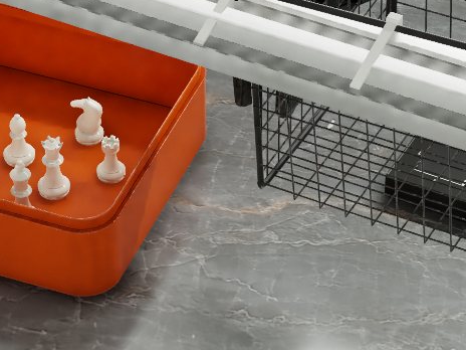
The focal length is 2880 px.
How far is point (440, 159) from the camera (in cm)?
178.7
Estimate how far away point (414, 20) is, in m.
1.926
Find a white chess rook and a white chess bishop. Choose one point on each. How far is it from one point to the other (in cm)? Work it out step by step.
White chess rook: at (108, 166), depth ≈ 180.3 cm
White chess bishop: at (19, 125), depth ≈ 180.8 cm
Offset across the image ≈ 6.1 cm
Depth offset = 180.8 − 180.3 = 0.5 cm
Distance = √(offset across the image² + depth offset²) = √(6.1² + 0.5²) = 6.1 cm
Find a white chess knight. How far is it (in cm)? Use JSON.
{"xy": [84, 132], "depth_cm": 183.4}
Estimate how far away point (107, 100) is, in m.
1.872
